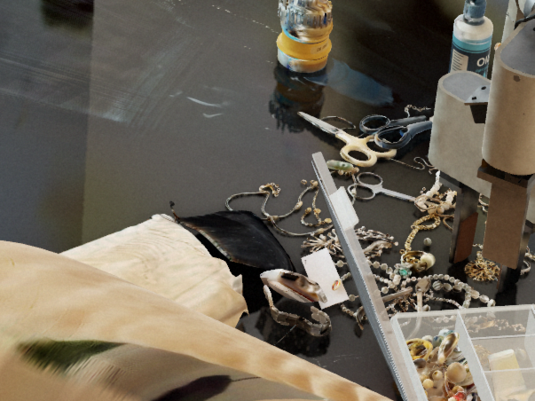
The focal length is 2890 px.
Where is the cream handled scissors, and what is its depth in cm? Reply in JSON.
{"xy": [358, 145], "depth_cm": 280.7}
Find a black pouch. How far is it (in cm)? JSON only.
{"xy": [254, 244], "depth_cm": 263.6}
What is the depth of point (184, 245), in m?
2.610
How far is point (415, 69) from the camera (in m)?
2.936
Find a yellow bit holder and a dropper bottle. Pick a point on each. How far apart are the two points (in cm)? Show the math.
Yellow bit holder: pixel (302, 19), depth ≈ 288.6 cm
Dropper bottle: pixel (477, 46), depth ≈ 285.3 cm
Difference in the image plane ≈ 17.4 cm
Depth difference = 288.6 − 285.3 = 3.3 cm
Distance = √(difference in the image plane² + depth difference²) = √(17.4² + 3.3²) = 17.7 cm
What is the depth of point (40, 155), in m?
2.787
